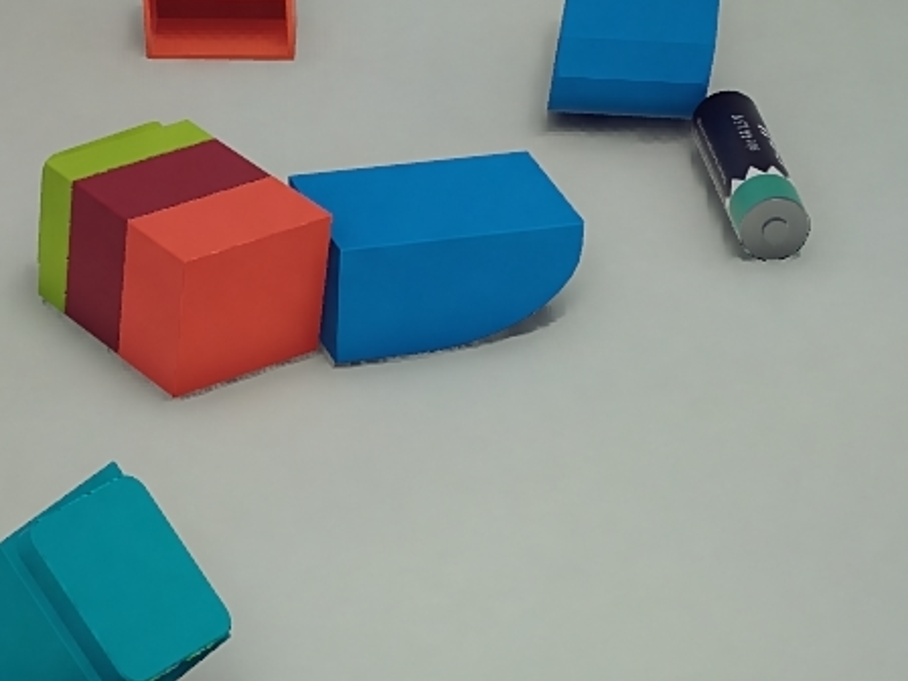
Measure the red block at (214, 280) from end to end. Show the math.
True size ~ 6.1 cm
Edge pixels: (42, 166), (316, 348)
Apparent size = sqrt((316 - 42)**2 + (348 - 166)**2) = 329 px
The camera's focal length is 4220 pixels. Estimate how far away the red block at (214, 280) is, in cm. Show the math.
Distance from the camera = focal length * true size / apparent size = 4220 * 6.1 / 329 = 78.2 cm
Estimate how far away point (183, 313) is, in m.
0.76
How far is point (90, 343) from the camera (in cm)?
79.4
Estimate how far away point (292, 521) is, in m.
0.74
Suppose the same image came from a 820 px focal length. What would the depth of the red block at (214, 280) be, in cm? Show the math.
Distance from the camera = focal length * true size / apparent size = 820 * 6.1 / 329 = 15.2 cm
